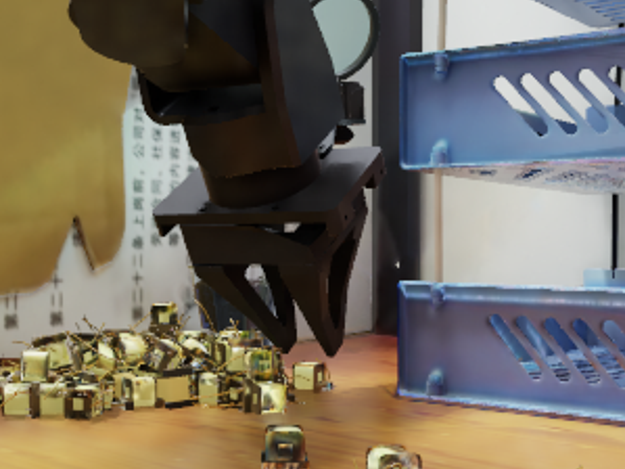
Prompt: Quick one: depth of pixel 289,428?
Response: Around 37 centimetres.

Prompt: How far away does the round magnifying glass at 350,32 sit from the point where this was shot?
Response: Around 61 centimetres.

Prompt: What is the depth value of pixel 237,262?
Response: Around 49 centimetres.

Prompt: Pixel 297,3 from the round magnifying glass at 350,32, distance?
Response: Around 17 centimetres.

